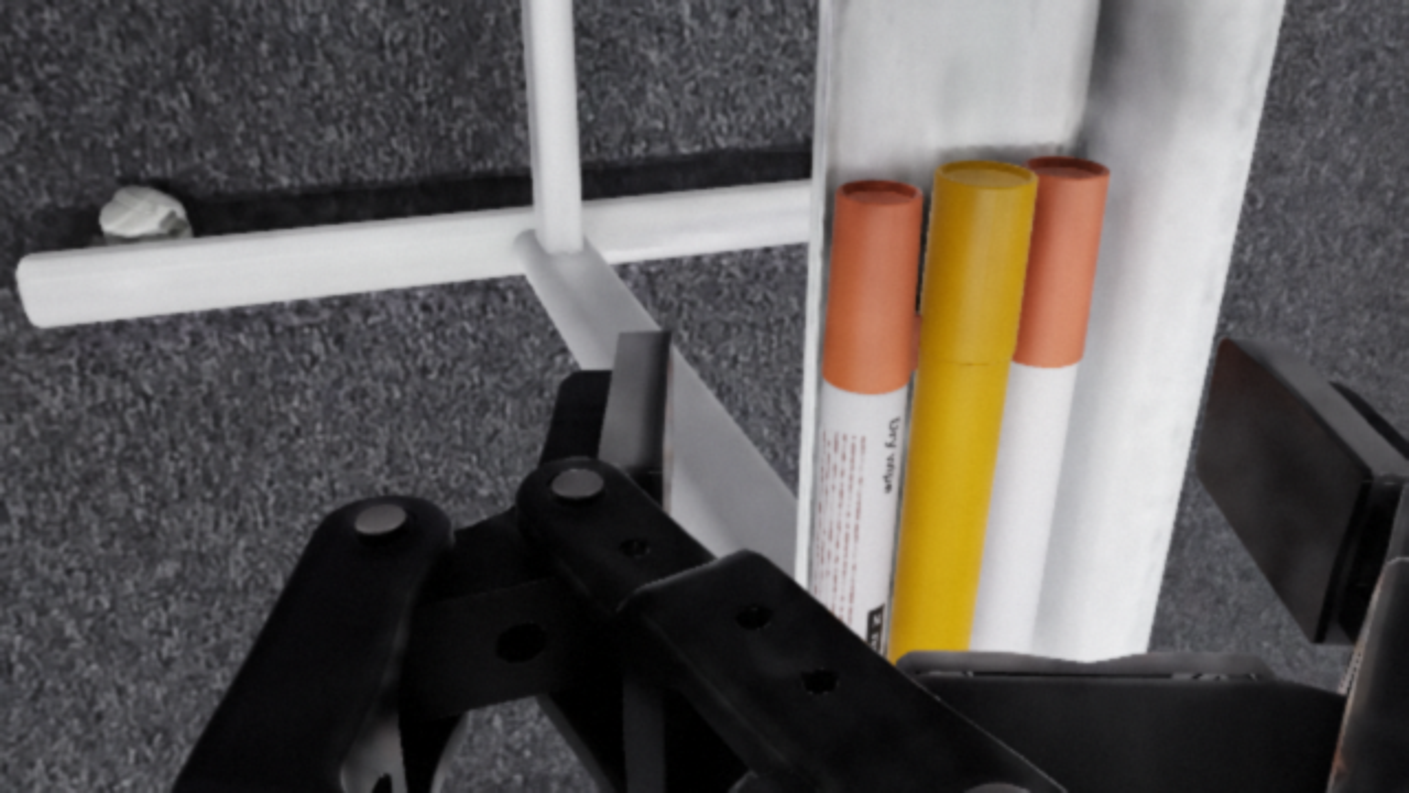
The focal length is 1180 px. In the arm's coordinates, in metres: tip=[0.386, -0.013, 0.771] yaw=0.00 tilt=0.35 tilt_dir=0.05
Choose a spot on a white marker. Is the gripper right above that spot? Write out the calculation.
White marker: pixel (853, 553)
Where the gripper would land: above the image
Gap right in the image ~ 0.023 m
Gap up in the image ~ -0.077 m
Image right, in the arm's axes = (cos(yaw), sin(yaw)) = (cos(0.00), sin(0.00)) = (1.000, 0.000)
Image up, in the arm's axes = (-sin(yaw), cos(yaw)) = (0.000, 1.000)
Move = gap right * image right + gap up * image up = 0.023 * (1.000, 0.000) + (-0.077) * (0.000, 1.000) = (0.023, -0.077) m
Target = tip + move = (0.386, -0.013) + (0.023, -0.077) = (0.409, -0.090) m
Length of the move = sqrt(0.023**2 + (-0.077)**2) = 0.080 m
Lined up (within 0.02 m)? 0.080 >= 0.02, so no
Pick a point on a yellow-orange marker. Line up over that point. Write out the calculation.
Yellow-orange marker: pixel (941, 468)
Where the gripper would land: above the image
Gap right in the image ~ 0.042 m
Gap up in the image ~ -0.058 m
Image right, in the arm's axes = (cos(yaw), sin(yaw)) = (cos(0.00), sin(0.00)) = (1.000, 0.000)
Image up, in the arm's axes = (-sin(yaw), cos(yaw)) = (0.000, 1.000)
Move = gap right * image right + gap up * image up = 0.042 * (1.000, 0.000) + (-0.058) * (0.000, 1.000) = (0.042, -0.058) m
Target = tip + move = (0.386, -0.013) + (0.042, -0.058) = (0.428, -0.071) m
Length of the move = sqrt(0.042**2 + (-0.058)**2) = 0.072 m
Lined up before the move (within 0.02 m)? 0.072 >= 0.02, so no
